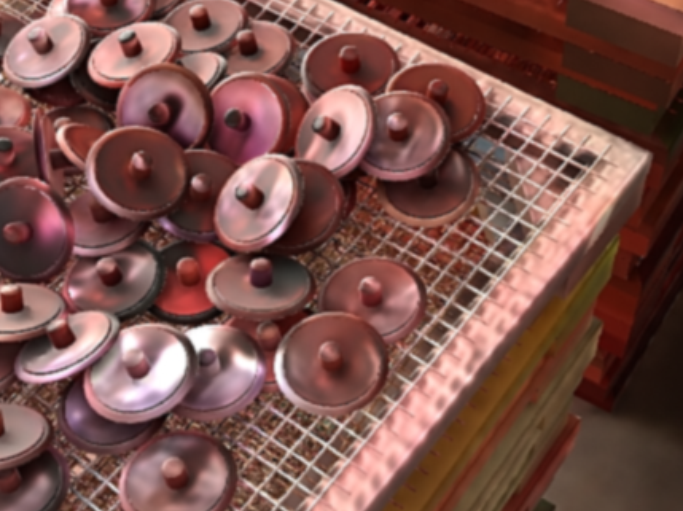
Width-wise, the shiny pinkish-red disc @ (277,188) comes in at 7 centimeters.
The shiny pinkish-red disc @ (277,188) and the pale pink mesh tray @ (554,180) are 20 centimeters apart.
